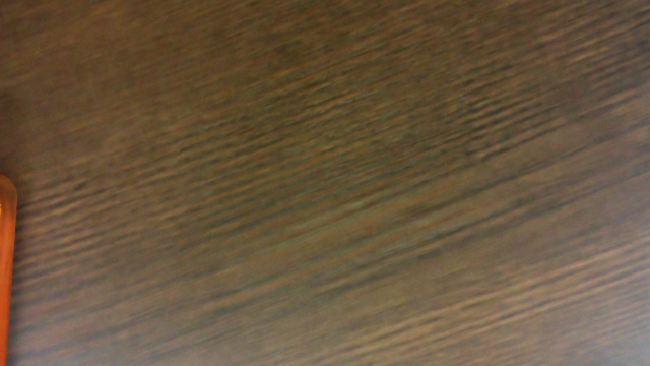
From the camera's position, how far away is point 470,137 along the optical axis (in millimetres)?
198

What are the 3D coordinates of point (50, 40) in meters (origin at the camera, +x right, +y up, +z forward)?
(-0.068, 0.036, 0.192)

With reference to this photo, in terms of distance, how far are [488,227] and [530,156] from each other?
0.070ft

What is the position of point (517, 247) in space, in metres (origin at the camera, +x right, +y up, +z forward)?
(0.051, -0.017, 0.204)

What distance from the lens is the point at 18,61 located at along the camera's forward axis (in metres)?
0.193

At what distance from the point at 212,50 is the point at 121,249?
0.188 ft

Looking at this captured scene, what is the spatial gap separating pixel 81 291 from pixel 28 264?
0.015 m

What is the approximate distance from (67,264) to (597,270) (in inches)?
5.52

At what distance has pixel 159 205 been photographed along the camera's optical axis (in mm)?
200

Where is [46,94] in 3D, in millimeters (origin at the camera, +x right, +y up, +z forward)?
(-70, 22, 195)

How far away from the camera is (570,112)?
198mm

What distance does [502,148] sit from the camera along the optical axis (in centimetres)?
19.9

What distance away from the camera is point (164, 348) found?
0.681 feet

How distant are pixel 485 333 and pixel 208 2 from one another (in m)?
0.113

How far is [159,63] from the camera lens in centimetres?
19.4

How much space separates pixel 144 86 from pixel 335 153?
5.1 centimetres

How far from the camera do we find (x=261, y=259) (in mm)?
203

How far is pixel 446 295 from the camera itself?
206 millimetres
